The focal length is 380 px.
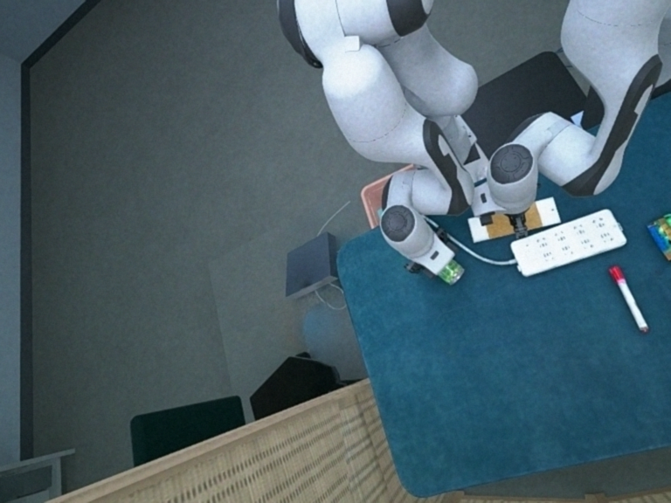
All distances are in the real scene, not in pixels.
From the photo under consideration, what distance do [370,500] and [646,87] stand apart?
102.6cm

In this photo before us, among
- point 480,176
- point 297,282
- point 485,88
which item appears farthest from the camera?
point 297,282

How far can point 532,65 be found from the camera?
5.212 feet

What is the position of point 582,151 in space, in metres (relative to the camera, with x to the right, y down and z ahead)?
(0.418, -0.170, 0.641)

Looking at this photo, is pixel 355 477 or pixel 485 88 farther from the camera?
pixel 485 88

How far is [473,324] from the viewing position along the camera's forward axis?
0.977 m

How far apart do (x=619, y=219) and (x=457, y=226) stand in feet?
1.195

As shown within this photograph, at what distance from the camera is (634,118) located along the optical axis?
551mm

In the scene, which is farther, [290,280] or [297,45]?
[290,280]

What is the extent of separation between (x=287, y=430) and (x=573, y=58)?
843mm

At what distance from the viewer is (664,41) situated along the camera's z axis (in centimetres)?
78.4

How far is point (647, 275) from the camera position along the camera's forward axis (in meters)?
0.841

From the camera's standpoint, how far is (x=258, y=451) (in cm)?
71.5

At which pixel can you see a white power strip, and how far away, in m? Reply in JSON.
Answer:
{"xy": [544, 250], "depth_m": 0.916}

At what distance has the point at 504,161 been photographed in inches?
26.22

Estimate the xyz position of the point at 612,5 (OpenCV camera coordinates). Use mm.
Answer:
(329, -293, 450)

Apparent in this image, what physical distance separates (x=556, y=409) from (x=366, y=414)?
1.793 ft

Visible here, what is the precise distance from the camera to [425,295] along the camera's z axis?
104.6 centimetres
